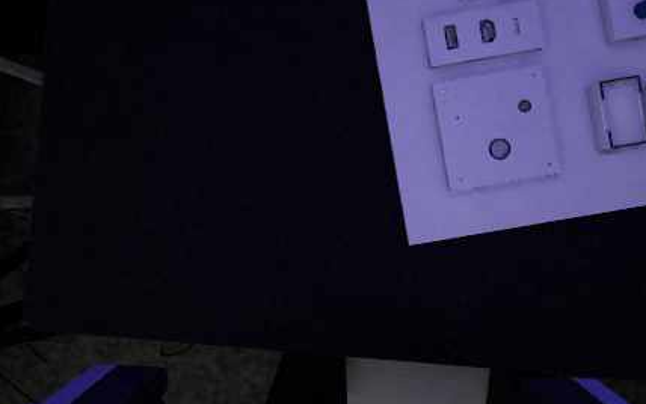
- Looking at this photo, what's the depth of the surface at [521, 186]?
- 36.1 cm
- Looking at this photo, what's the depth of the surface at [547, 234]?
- 36.8 cm
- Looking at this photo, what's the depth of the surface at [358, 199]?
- 37.6 cm
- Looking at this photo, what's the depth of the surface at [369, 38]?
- 37.0 cm
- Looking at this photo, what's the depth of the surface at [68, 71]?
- 38.6 cm
